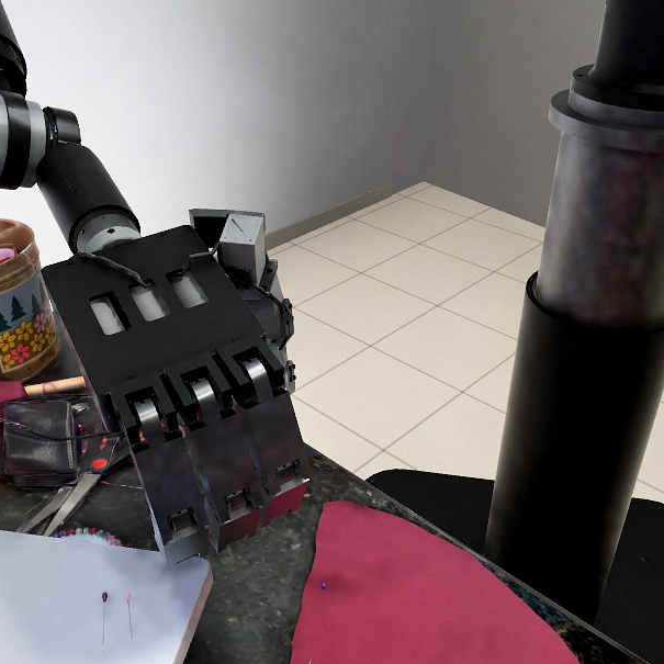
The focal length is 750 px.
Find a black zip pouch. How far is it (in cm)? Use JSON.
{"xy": [30, 465], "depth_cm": 65.2}
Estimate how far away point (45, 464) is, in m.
0.654
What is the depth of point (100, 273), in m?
0.465
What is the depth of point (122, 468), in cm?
68.4
